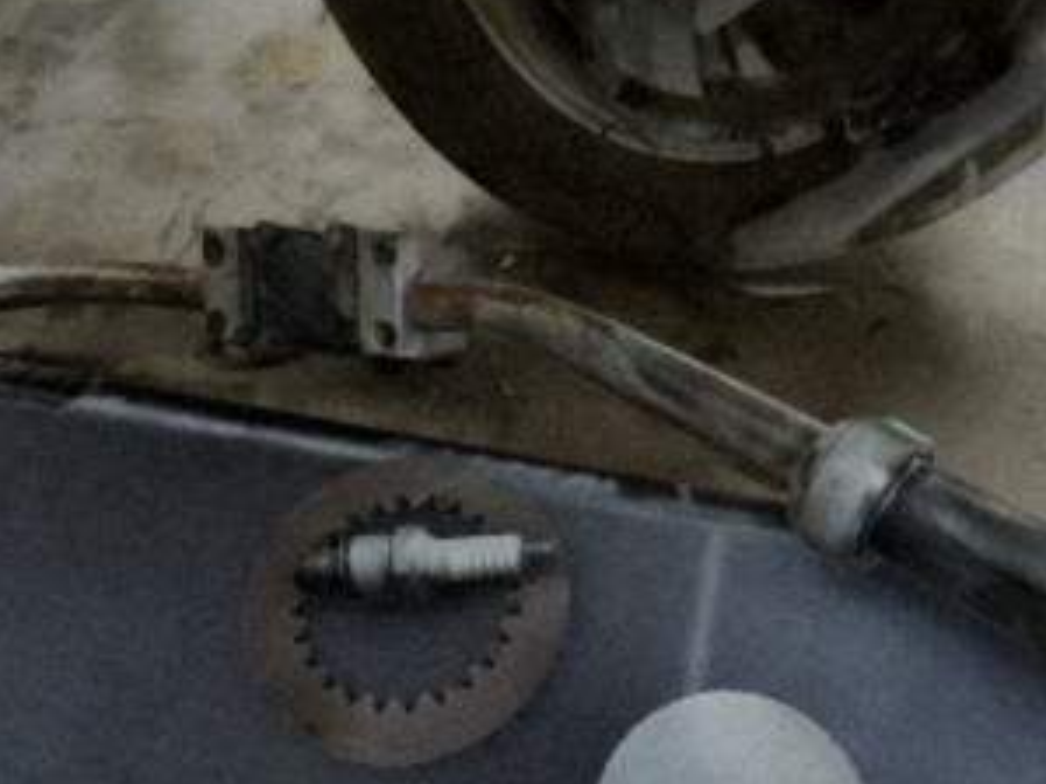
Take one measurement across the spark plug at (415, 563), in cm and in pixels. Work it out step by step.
Real size ≈ 6.6 cm
Edge pixels: (298, 563), (528, 563)
Apparent size = 528 - 298 = 230 px
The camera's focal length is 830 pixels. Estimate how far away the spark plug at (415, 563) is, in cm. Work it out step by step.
Distance from the camera = focal length · real size / apparent size = 830 · 6.6 / 230 = 23.8 cm
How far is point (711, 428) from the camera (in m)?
0.252
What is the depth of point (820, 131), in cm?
42.7
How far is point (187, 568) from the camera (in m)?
0.254
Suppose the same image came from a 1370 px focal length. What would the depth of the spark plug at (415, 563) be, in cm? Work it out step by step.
Distance from the camera = focal length · real size / apparent size = 1370 · 6.6 / 230 = 39.3 cm
